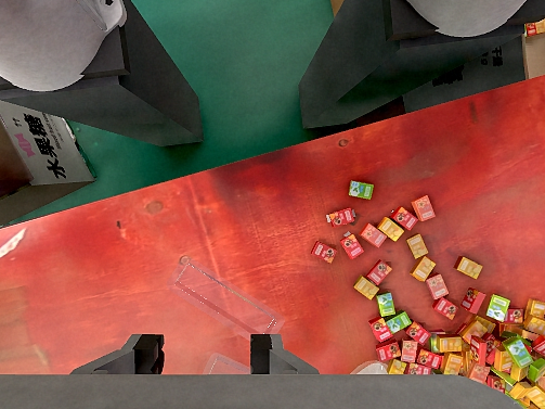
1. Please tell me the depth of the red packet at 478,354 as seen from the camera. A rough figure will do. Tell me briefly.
Somewhere near 38 cm.
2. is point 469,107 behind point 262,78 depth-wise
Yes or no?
No.
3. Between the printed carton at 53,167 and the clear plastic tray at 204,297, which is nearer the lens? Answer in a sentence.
The clear plastic tray is closer.
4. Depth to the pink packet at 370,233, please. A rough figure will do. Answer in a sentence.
The depth is 38 cm.
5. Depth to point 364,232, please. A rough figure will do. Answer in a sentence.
I'd say 38 cm.
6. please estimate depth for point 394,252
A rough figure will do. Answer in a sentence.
The camera is 39 cm from point 394,252.
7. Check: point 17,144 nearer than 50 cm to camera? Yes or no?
No.
